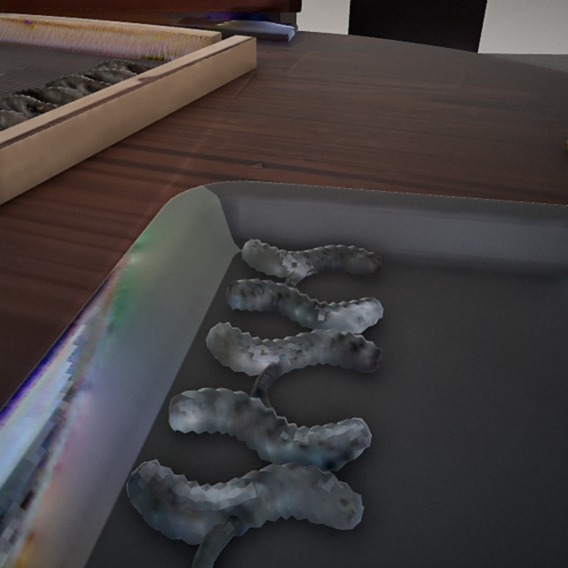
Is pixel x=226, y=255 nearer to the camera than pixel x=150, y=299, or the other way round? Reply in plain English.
In the comparison between pixel x=150, y=299 and pixel x=226, y=255, the closer to the camera is pixel x=150, y=299.
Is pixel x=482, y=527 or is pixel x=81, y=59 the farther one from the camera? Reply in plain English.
Between pixel x=81, y=59 and pixel x=482, y=527, the one that lies farther from the camera is pixel x=81, y=59.
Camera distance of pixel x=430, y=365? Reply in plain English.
By my estimate, pixel x=430, y=365 is 16.0 centimetres from the camera.
